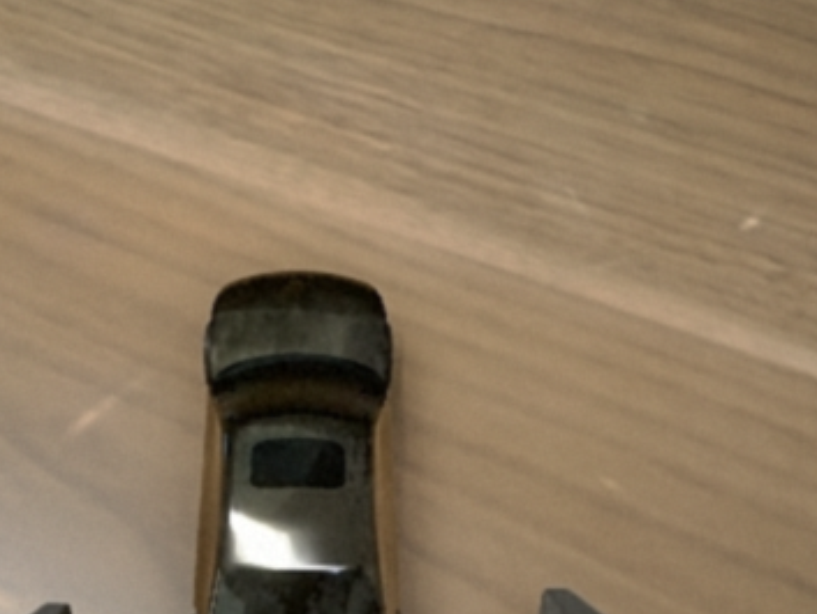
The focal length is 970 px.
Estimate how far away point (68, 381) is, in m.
0.159
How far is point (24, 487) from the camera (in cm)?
15.0
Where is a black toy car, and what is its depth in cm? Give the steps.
Position in the image: (283, 506)
Endpoints: (199, 522), (395, 522)
Size in the image = 395 - 199 = 196 px
Real size ~ 2.8 cm
Distance = focal length * real size / size in the image = 970 * 2.8 / 196 = 13.9 cm
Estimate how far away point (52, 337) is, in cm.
16.3
